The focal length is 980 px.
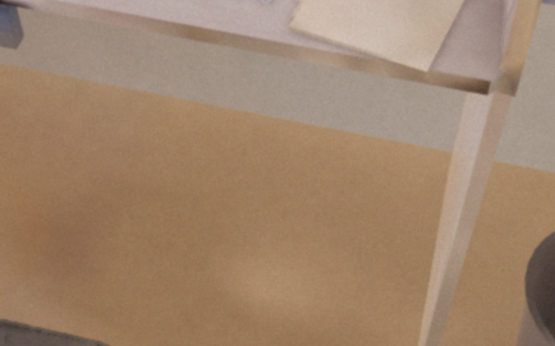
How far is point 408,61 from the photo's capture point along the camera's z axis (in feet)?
2.781

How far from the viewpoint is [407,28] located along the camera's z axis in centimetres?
87.4

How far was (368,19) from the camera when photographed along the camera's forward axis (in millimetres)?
880

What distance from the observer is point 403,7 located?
35.09 inches

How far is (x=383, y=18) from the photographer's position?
2.891 feet

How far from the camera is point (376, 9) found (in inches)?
34.98

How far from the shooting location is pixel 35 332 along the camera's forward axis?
123.4 centimetres
